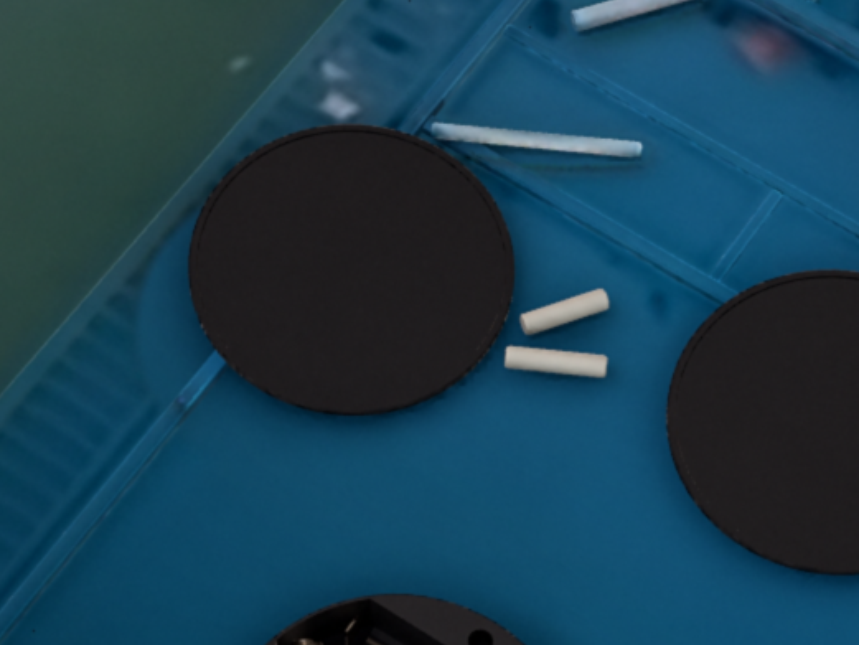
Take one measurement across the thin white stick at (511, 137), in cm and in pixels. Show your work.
Physical span: about 4.4 cm
Endpoints: (430, 130), (641, 150)
Span in the image = sqrt((641 - 430)^2 + (150 - 130)^2) = 212 px
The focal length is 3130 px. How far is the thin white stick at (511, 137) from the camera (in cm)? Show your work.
Depth = focal length * physical span / span in the image = 3130 * 4.4 / 212 = 65.0 cm
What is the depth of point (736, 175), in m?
0.650
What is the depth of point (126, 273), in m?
0.645
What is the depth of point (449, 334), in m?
0.632
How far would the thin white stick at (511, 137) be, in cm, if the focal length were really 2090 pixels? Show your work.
Depth = focal length * physical span / span in the image = 2090 * 4.4 / 212 = 43.4 cm
